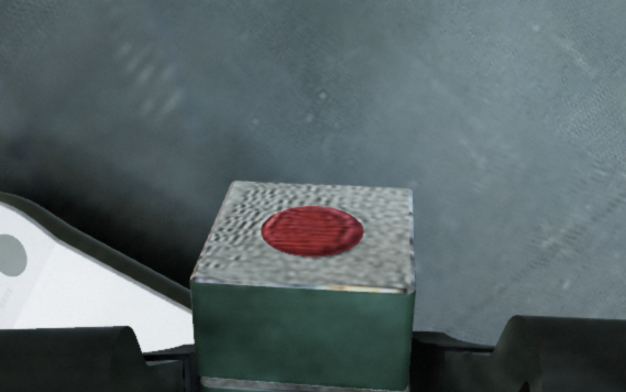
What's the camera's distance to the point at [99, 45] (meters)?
0.241
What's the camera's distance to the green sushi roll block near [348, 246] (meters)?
0.139
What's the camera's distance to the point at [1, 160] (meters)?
0.259
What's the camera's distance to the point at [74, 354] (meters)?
0.099
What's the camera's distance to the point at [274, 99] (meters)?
0.244
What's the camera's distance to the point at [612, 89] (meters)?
0.235
